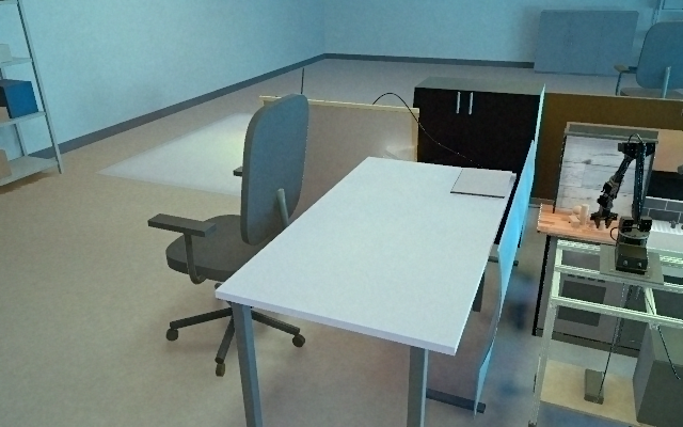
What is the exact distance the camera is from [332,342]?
2443 millimetres

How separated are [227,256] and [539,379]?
4.133 feet

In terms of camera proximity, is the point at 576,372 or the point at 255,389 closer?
the point at 255,389

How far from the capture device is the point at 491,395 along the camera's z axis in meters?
2.124

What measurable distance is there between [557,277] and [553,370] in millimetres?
405

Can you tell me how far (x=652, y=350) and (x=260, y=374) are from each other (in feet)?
4.785

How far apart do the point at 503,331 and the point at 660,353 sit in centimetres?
85.6

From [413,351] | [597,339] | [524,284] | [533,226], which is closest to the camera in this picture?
[413,351]

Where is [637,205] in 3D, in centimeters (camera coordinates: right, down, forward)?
(100.9, -2.7, 182.7)

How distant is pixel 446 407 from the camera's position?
6.796 ft

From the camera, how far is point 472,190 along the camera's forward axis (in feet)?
7.153

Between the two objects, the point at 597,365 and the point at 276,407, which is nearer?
the point at 276,407

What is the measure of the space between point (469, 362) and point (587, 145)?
3.441ft

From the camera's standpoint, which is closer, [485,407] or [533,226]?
[485,407]

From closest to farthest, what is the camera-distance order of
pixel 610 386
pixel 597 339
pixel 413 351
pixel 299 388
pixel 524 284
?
pixel 413 351, pixel 610 386, pixel 299 388, pixel 597 339, pixel 524 284

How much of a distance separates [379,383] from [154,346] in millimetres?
1039

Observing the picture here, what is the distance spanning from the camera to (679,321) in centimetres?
155.5

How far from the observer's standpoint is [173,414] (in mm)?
2060

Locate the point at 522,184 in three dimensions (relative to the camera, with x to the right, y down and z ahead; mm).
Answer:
(774, -126, 2295)

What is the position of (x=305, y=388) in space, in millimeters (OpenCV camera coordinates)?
(-145, 709, 2179)

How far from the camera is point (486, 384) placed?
2178 millimetres

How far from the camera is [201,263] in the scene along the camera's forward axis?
2155mm

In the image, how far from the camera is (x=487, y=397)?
6.935ft
